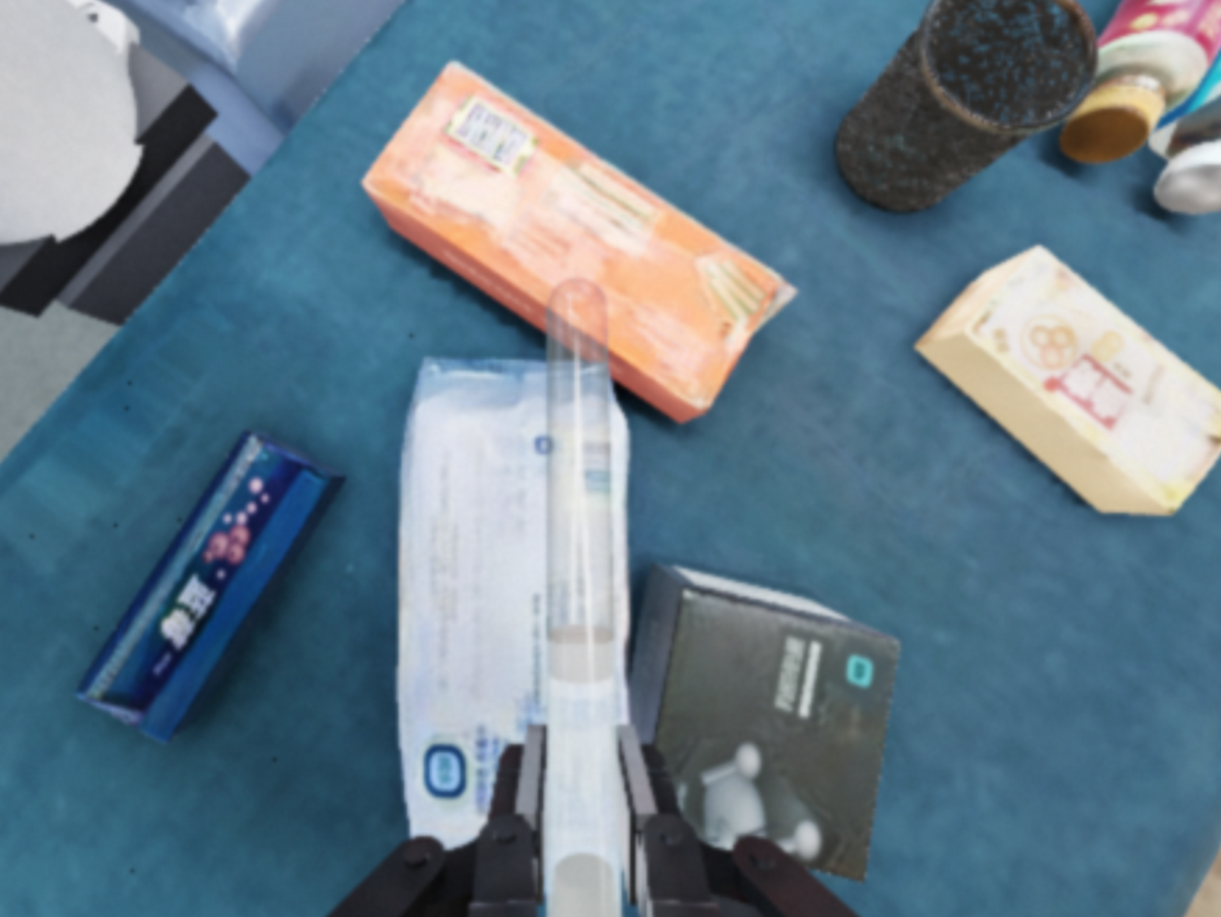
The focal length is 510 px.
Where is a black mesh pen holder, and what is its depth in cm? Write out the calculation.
Position in the image: (901, 160)
Opposite edges: (917, 25), (1002, 155)
Size in pixels = √((1002 − 917)² + (155 − 25)²) = 155 px
Real size ≈ 8.2 cm
Distance = focal length × real size ÷ size in pixels = 510 × 8.2 ÷ 155 = 27.0 cm
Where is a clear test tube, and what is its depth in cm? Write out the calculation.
Position in the image: (592, 687)
Opposite edges: (547, 617), (613, 617)
Size in pixels = 613 − 547 = 66 px
Real size ≈ 1.9 cm
Distance = focal length × real size ÷ size in pixels = 510 × 1.9 ÷ 66 = 14.7 cm
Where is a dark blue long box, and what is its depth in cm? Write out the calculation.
Position in the image: (274, 514)
Opposite edges: (125, 721), (300, 449)
Size in pixels = √((300 − 125)² + (721 − 449)²) = 323 px
Real size ≈ 16.7 cm
Distance = focal length × real size ÷ size in pixels = 510 × 16.7 ÷ 323 = 26.4 cm
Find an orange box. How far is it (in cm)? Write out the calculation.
Position in the image: (653, 271)
Opposite edges: (401, 128), (739, 356)
Size in pixels = √((739 − 401)² + (356 − 128)²) = 408 px
Real size ≈ 21.9 cm
Distance = focal length × real size ÷ size in pixels = 510 × 21.9 ÷ 408 = 27.4 cm
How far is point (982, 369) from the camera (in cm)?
29.6
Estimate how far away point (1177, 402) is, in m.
0.283
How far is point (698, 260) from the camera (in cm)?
27.4
